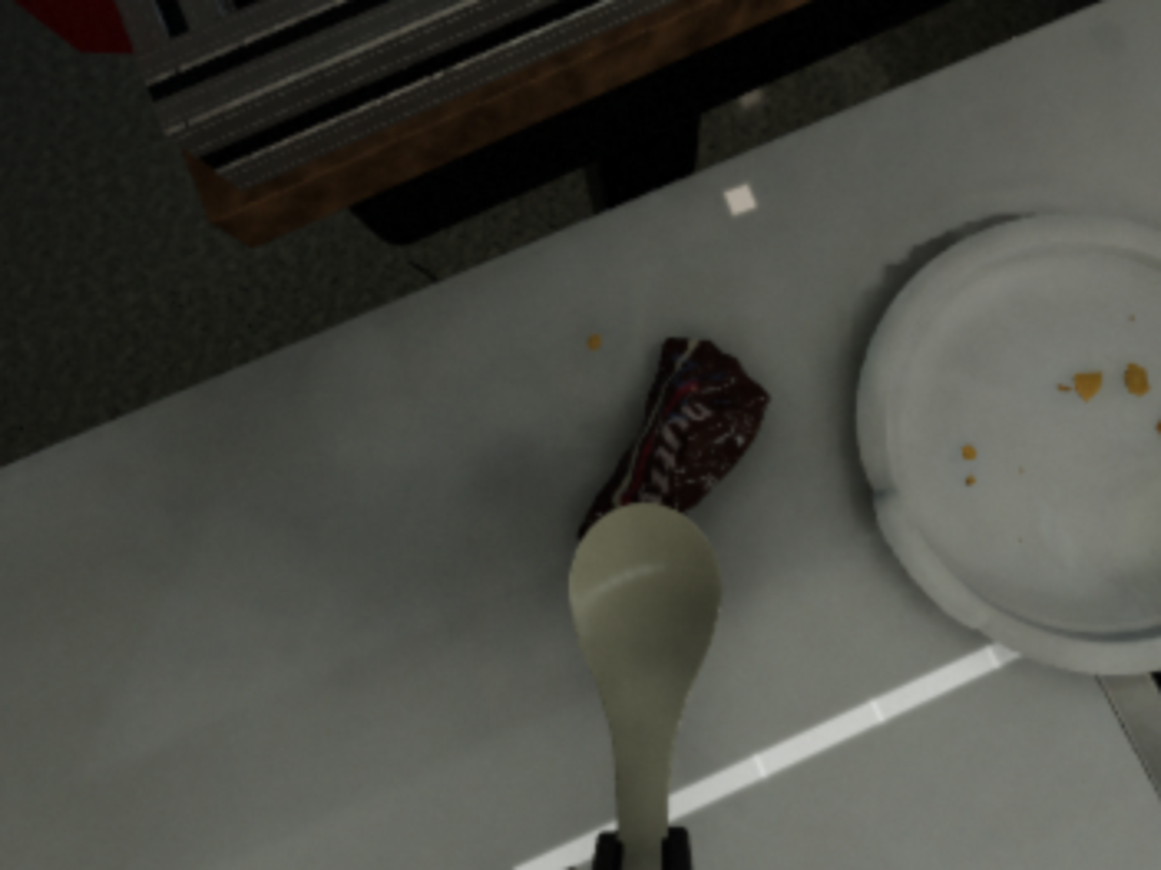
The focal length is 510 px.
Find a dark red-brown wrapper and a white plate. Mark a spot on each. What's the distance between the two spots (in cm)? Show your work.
Dark red-brown wrapper: pixel (692, 391), depth ~ 17.0 cm
White plate: pixel (1003, 458), depth ~ 17.9 cm
Gap in the image plane ~ 11.1 cm
Depth gap = 17.9 - 17.0 = 0.9 cm
Straight-line distance = sqrt(gap in the image plane**2 + depth gap**2) = sqrt(11.1**2 + 0.9**2) = 11.1 cm
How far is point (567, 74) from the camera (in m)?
0.26
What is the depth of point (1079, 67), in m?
0.20
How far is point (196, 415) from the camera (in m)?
0.19
